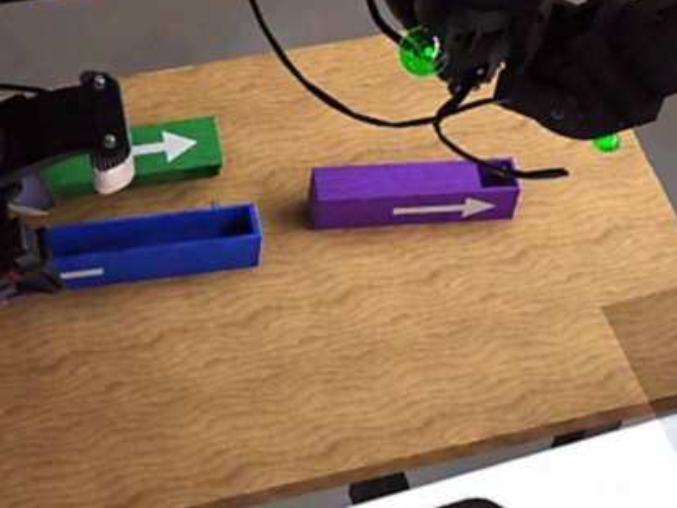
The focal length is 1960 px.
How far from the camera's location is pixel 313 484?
1211 millimetres

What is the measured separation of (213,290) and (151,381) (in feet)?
0.262

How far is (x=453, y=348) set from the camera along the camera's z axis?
50.03 inches

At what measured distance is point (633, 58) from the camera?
1.023 metres

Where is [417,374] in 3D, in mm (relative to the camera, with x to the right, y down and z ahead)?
(50, 77, 1256)

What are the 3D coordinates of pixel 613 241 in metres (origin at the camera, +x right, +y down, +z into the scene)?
(0.189, -0.008, 1.336)

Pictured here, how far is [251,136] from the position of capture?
4.450 ft

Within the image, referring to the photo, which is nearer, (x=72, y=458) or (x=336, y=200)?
(x=72, y=458)

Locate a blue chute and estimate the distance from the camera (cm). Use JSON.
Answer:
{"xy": [189, 249], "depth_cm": 125.9}

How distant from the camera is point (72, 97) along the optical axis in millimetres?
1159

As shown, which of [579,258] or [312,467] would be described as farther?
[579,258]

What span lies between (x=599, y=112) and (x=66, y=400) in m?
0.391

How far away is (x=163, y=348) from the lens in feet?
4.094

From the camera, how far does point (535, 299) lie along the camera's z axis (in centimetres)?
130.1

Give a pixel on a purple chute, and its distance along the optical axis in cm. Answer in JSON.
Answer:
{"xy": [353, 192], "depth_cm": 129.4}

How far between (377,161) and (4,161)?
0.305 metres

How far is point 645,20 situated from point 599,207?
35.7 cm

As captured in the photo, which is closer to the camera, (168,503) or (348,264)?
(168,503)

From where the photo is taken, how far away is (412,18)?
107.5 cm
